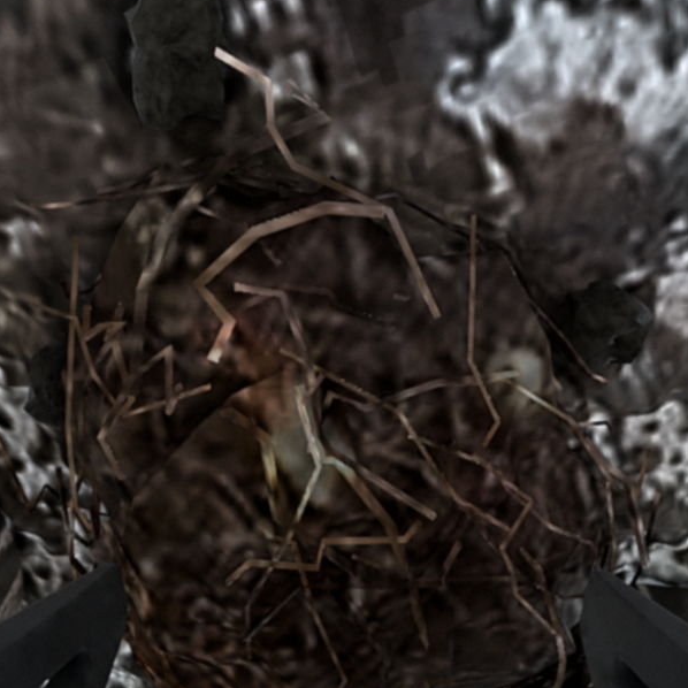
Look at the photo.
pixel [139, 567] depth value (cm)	11.1
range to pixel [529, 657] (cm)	12.5
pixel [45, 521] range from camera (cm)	15.9
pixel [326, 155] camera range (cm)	11.3
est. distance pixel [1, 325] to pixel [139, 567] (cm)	6.6
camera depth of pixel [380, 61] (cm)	10.6
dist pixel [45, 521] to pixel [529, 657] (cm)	13.1
